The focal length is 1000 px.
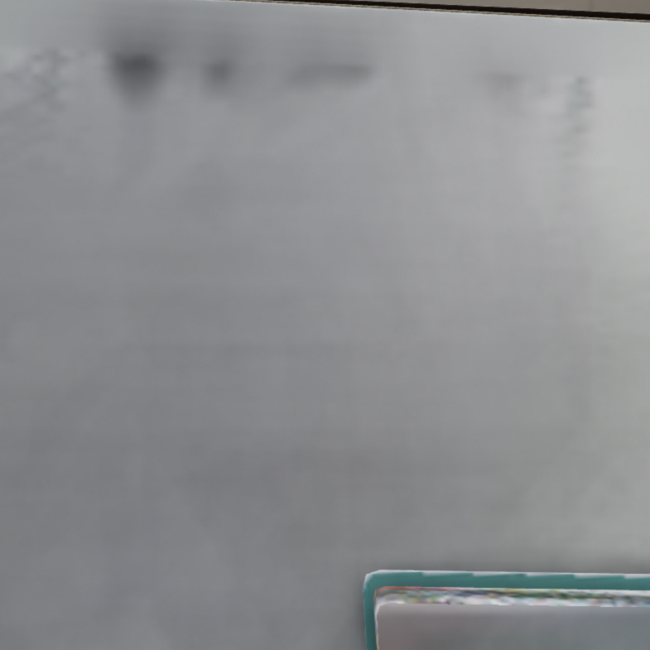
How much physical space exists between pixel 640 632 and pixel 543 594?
0.050 ft

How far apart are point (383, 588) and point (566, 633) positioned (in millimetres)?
29

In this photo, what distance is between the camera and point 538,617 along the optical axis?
152mm

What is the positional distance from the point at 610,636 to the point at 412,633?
0.098 ft

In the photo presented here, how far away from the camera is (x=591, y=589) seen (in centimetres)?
15.9

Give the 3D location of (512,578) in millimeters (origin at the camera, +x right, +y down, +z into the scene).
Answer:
(30, 40, 160)

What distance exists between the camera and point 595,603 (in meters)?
0.153

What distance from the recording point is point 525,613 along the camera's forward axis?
0.499 ft

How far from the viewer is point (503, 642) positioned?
0.500ft

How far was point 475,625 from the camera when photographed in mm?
152

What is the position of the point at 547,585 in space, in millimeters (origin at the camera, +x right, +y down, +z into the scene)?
(36, 42, 159)

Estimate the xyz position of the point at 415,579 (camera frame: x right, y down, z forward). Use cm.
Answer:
(1.4, 4.1, 16.0)

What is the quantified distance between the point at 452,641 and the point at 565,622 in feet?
0.057

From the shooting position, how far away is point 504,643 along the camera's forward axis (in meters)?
0.152

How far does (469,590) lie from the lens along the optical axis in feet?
0.517

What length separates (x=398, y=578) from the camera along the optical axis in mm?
160
